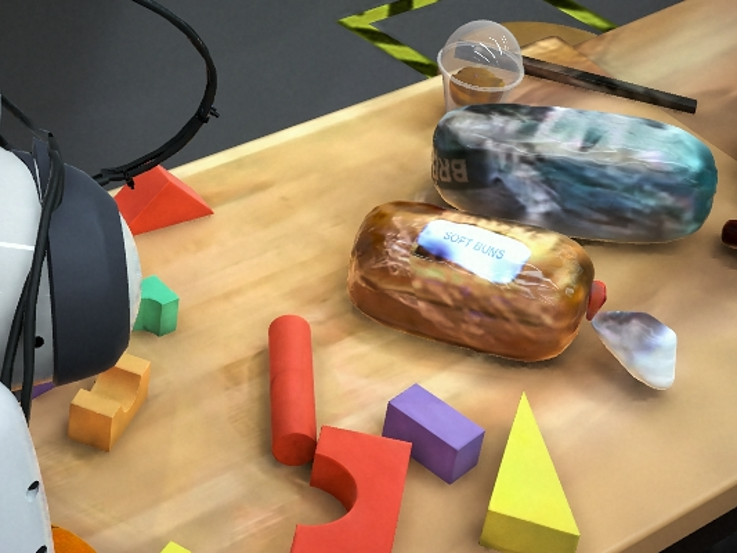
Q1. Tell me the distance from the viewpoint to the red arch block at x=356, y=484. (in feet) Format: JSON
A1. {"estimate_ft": 5.1}

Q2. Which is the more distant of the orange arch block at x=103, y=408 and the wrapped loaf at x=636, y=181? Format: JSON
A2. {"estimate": "wrapped loaf"}

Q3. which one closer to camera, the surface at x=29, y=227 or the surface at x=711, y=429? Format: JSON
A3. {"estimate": "surface at x=29, y=227"}

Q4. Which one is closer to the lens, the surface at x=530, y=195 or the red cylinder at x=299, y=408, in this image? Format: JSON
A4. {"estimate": "red cylinder at x=299, y=408"}

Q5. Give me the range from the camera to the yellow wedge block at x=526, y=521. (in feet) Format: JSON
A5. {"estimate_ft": 5.1}

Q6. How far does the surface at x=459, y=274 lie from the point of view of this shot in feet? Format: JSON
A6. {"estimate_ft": 5.6}

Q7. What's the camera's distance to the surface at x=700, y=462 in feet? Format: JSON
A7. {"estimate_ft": 5.6}

